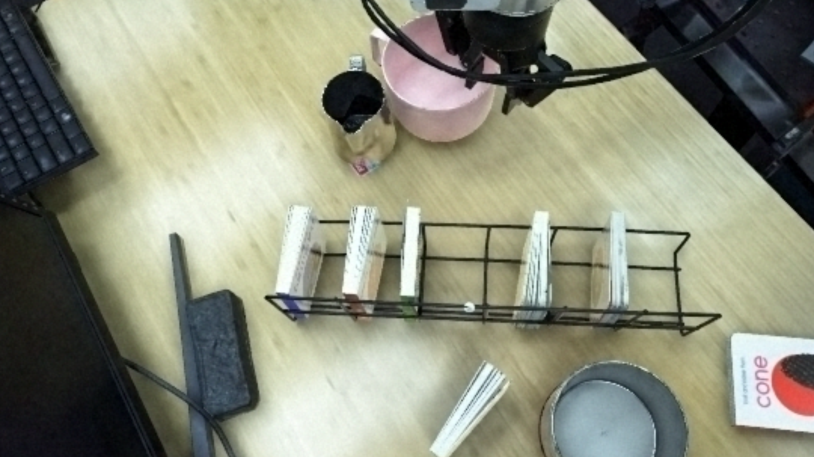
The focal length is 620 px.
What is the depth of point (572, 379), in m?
0.54
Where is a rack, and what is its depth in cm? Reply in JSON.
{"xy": [347, 312], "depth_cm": 60.0}
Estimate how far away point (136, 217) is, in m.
0.71
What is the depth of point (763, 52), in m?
0.78
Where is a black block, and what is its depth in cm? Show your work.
Pixel: (235, 376)
Edges: (212, 292), (234, 417)
Size in pixels = √((234 − 212)² + (417 − 292)²) = 127 px
True size ≈ 12.9 cm
Depth = focal length × true size ÷ size in pixels = 620 × 12.9 ÷ 127 = 63.0 cm
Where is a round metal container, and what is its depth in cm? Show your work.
Pixel: (630, 442)
Edges: (538, 431), (688, 431)
Size in pixels = 688 − 538 = 150 px
True size ≈ 12.9 cm
Depth = focal length × true size ÷ size in pixels = 620 × 12.9 ÷ 150 = 53.3 cm
